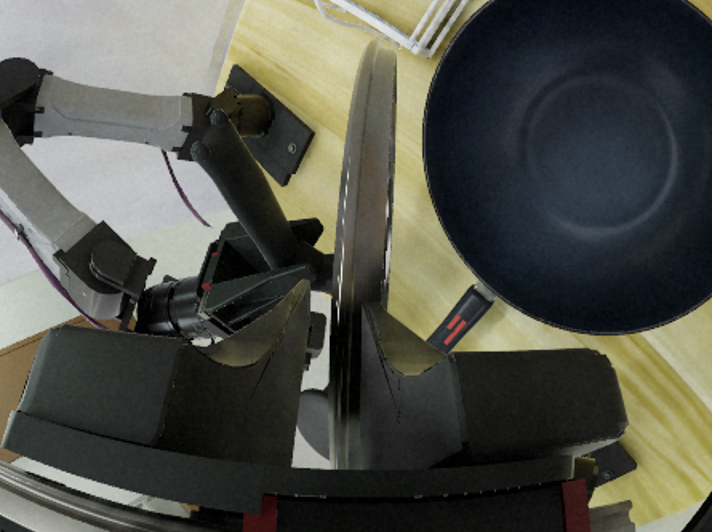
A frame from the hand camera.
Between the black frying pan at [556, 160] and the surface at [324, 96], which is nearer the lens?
the black frying pan at [556, 160]
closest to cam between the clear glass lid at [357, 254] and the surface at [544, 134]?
the clear glass lid at [357, 254]
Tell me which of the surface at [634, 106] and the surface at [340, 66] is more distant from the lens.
the surface at [340, 66]
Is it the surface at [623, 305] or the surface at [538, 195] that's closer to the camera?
the surface at [623, 305]
